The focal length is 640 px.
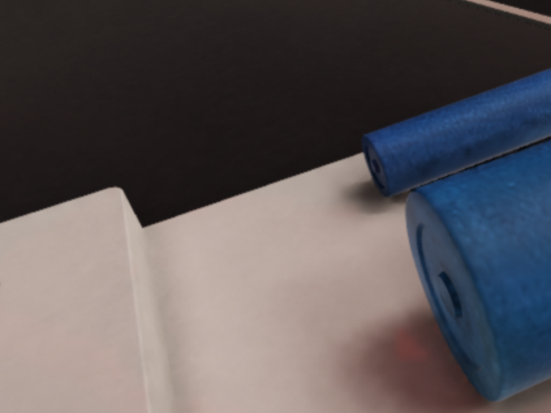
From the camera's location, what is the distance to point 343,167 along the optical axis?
158 mm

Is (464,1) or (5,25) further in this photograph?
(5,25)

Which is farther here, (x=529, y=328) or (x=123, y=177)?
(x=123, y=177)

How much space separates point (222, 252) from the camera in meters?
0.143

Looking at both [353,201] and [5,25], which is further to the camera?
[5,25]

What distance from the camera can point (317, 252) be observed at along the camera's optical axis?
5.26 inches

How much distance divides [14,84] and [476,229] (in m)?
0.240

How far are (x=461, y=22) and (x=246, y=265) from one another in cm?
14.2

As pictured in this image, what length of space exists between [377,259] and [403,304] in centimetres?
1.4

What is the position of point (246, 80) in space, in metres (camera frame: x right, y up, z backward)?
(-0.008, 0.043, -0.231)

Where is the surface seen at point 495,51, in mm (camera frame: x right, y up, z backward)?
(72, 51, -204)

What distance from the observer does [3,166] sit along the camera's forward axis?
0.220m

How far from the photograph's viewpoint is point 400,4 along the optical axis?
258 mm

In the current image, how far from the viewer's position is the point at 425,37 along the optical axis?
226mm

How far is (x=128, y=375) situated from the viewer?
0.329ft

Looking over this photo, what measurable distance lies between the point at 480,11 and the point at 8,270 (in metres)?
0.182

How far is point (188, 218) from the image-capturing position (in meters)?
0.157

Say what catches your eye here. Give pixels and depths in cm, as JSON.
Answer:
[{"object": "thin blue rod", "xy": [463, 138], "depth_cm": 13.5}]
